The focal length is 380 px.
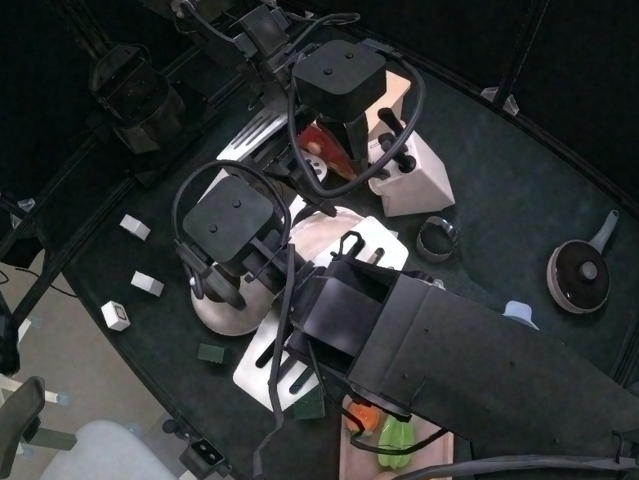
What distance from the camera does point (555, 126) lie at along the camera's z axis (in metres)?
0.57

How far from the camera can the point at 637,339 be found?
1.435 ft

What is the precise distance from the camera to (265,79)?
0.883ft

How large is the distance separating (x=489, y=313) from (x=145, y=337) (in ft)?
1.76

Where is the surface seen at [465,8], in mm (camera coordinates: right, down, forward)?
(240, -380, 512)

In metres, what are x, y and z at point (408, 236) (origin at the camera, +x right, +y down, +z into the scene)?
(0.131, -0.005, 0.552)

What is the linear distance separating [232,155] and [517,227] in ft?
1.52

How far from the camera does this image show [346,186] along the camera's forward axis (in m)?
0.20

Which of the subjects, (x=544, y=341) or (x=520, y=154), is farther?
(x=520, y=154)

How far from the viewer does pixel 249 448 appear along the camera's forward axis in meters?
0.46

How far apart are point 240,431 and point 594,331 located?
550mm

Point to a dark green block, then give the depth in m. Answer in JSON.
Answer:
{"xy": [310, 407], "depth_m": 0.442}

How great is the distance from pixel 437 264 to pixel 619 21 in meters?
0.45

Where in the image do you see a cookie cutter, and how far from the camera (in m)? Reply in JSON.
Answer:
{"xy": [449, 227], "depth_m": 0.478}

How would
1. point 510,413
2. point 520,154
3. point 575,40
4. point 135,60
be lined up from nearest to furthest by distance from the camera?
point 510,413
point 575,40
point 135,60
point 520,154

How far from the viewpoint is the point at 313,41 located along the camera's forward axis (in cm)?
72.2

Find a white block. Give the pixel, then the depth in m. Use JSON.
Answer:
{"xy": [116, 320], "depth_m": 0.502}

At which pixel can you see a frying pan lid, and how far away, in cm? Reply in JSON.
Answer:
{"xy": [581, 289], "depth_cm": 45.3}

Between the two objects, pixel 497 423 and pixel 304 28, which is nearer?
pixel 497 423

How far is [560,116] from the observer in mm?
540

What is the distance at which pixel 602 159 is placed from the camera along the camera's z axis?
530mm
